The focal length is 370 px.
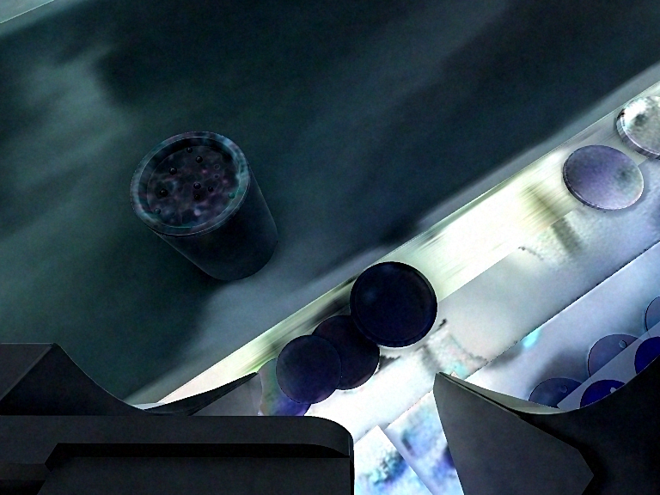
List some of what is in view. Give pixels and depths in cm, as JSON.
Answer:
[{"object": "black cylinder", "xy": [213, 212], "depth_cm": 21.9}, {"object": "round cap", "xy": [622, 185], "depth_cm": 28.1}, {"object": "black disc", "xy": [357, 366], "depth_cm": 24.6}]

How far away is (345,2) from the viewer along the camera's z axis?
40.8 cm

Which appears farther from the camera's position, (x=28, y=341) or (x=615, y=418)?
(x=28, y=341)

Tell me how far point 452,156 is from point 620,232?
0.139 metres

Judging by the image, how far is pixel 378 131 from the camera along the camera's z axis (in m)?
0.346

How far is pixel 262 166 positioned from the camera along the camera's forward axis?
33.8 cm

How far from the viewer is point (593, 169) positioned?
287mm

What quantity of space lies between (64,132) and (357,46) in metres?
0.305

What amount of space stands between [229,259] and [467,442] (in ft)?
0.605

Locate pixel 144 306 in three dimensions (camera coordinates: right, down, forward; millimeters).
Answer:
(-148, 47, 296)

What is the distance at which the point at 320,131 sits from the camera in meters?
0.348

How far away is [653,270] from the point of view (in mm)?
255

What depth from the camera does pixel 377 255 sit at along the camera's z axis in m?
0.302

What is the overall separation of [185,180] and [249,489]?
21.9 cm

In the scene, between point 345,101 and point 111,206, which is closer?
point 111,206

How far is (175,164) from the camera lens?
0.232 metres

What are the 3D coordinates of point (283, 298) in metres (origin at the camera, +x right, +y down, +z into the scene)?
(-0.037, 0.041, 0.293)

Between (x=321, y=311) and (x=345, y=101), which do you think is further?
(x=345, y=101)
